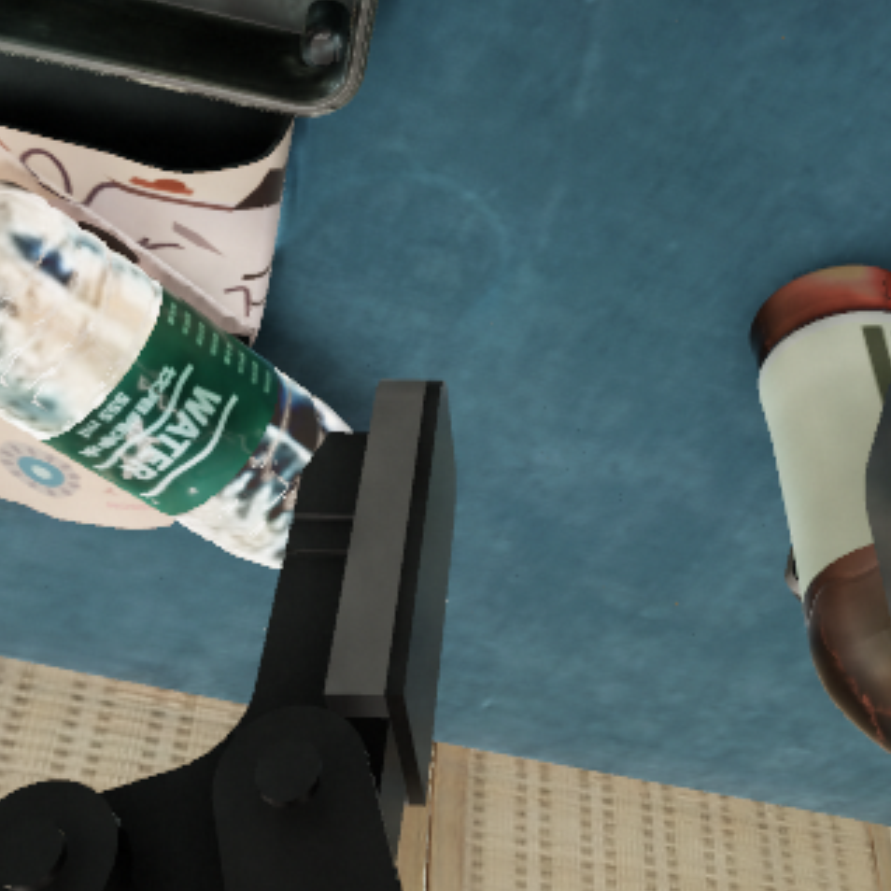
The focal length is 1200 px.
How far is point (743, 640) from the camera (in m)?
0.628
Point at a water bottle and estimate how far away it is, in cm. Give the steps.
Position in the image: (4, 326)
Edge pixels: (61, 453), (162, 284)
Apparent span = sqrt((162 - 61)^2 + (453 - 284)^2) = 197 px
Physical span: about 6.4 cm
Distance from the camera = focal length * physical span / apparent span = 1200 * 6.4 / 197 = 39.0 cm
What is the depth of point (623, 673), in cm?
65.0
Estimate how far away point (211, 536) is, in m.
0.430
